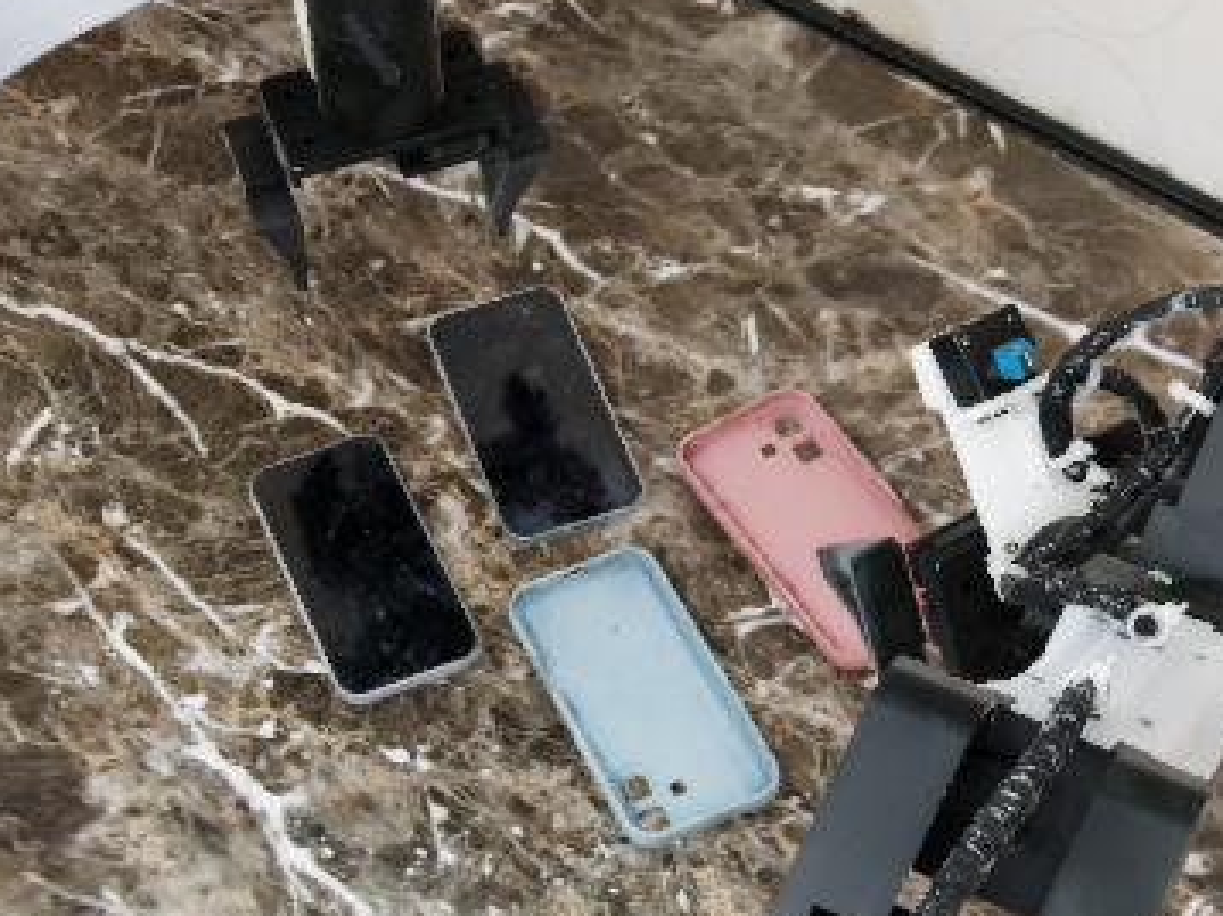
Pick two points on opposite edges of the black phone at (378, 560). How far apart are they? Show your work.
Physical size ≈ 7.0 cm
Edges: (297, 597), (430, 538)
Size in the image = sqrt((430 - 297)^2 + (597 - 538)^2) = 145 px
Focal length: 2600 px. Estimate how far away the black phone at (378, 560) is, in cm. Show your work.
Distance from the camera = focal length * physical size / size in the image = 2600 * 7.0 / 145 = 125.5 cm
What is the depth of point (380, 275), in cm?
135.5
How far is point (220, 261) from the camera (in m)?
1.37
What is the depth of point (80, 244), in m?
1.39
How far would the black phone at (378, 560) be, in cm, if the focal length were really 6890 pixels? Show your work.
Distance from the camera = focal length * physical size / size in the image = 6890 * 7.0 / 145 = 332.6 cm
